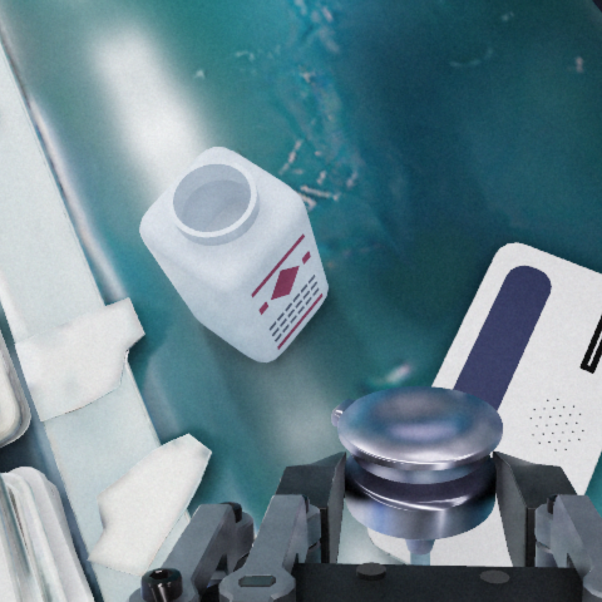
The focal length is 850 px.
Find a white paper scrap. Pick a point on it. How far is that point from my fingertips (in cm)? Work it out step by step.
Where the fingertips would meet: pixel (419, 461), depth ~ 23.3 cm
White paper scrap: pixel (131, 536), depth ~ 37.0 cm
Ahead = object depth - fingertip depth = 37.0 - 23.3 = 13.7 cm
Right of the fingertips ~ -11.8 cm
Down from the fingertips ~ 5.8 cm
Distance = sqrt(ahead**2 + right**2 + down**2) = sqrt(13.7**2 + (-11.8)**2 + 5.8**2) = 19.0 cm
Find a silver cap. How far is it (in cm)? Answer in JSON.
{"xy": [400, 467], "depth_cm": 20.1}
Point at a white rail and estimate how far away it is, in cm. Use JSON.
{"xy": [19, 211], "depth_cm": 44.4}
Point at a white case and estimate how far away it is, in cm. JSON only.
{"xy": [70, 563], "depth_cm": 36.1}
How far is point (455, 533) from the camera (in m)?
0.21
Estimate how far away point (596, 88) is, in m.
0.46
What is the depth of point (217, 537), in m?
0.14
